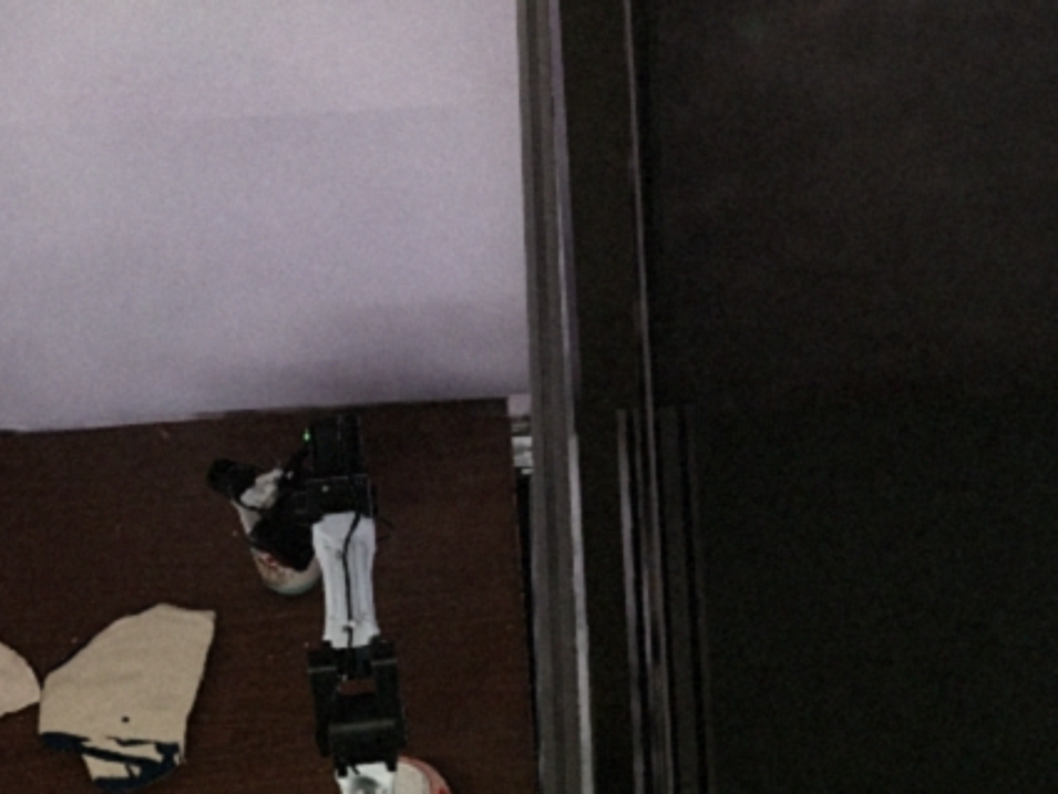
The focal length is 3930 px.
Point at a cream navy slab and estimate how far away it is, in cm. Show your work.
Location: (142, 710)
Endpoints: (49, 674), (191, 708)
Span in pixels = sqrt((191 - 49)**2 + (708 - 674)**2) = 146 px
Real span ~ 17.0 cm
Depth = focal length * real span / span in pixels = 3930 * 17.0 / 146 = 457.6 cm
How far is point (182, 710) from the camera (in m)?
4.382
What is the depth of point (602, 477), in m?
5.417
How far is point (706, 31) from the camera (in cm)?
403.1
